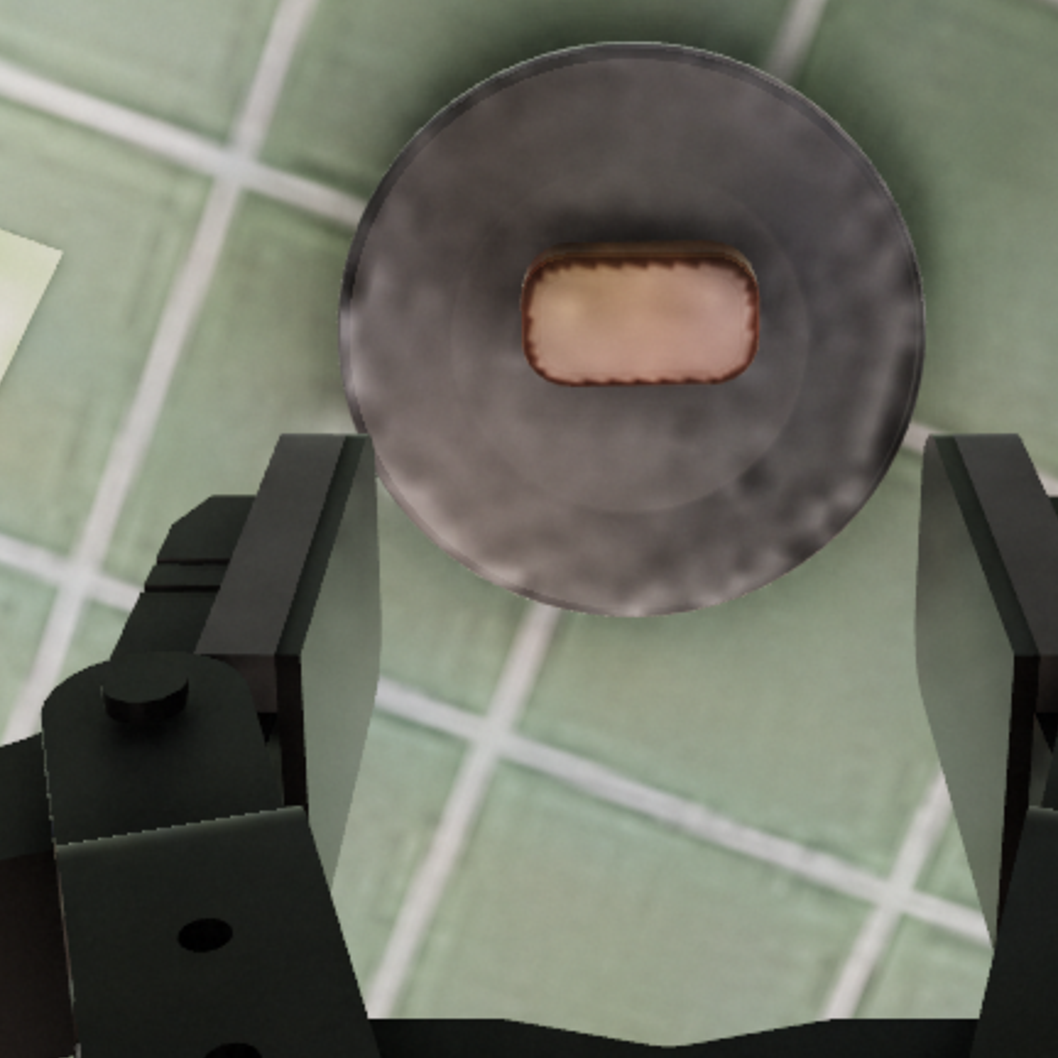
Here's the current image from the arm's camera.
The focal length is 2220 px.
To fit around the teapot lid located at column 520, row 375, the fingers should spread 0.059 metres.
